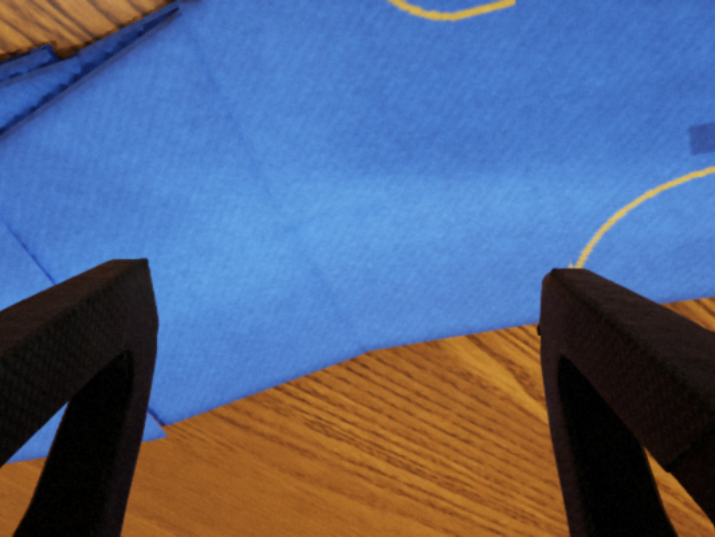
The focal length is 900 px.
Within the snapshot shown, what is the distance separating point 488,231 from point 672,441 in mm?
215

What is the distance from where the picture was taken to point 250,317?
0.326 m

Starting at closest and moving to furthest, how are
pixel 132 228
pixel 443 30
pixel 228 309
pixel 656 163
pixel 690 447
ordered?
1. pixel 690 447
2. pixel 443 30
3. pixel 656 163
4. pixel 132 228
5. pixel 228 309

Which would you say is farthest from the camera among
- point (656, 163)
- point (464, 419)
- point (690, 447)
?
point (464, 419)

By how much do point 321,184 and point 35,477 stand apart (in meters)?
0.264

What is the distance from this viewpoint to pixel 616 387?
96 millimetres

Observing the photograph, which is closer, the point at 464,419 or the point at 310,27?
the point at 310,27

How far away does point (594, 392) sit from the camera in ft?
0.392

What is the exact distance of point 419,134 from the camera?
0.879 feet

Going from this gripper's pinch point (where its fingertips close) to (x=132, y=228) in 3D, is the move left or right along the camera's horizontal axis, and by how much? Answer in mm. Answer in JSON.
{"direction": "left", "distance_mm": 73}

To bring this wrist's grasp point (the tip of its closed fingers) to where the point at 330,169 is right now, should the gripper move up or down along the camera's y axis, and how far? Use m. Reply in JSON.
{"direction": "up", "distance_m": 0.036}

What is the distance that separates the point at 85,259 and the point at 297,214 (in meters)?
0.074

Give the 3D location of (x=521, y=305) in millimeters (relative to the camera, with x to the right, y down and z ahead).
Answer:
(57, 13, 314)

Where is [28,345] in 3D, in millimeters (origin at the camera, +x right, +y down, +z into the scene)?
(-32, 8, 89)

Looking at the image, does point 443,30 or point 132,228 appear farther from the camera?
point 132,228

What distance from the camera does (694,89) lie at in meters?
0.247

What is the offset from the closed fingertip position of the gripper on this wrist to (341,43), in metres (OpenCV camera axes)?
(-0.004, -0.068, 0.118)

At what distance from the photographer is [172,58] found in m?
0.258

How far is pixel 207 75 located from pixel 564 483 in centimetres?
18.1

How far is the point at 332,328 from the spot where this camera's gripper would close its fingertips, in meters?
0.201

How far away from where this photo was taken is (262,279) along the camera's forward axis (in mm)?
315

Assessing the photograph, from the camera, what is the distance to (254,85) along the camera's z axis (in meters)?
0.262

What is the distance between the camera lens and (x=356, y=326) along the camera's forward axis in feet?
1.090

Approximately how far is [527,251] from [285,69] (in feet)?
0.329

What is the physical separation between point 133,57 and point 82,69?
2.5 cm

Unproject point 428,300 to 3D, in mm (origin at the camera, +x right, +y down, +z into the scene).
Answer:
(25, 11, 318)

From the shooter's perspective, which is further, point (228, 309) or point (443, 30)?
point (228, 309)
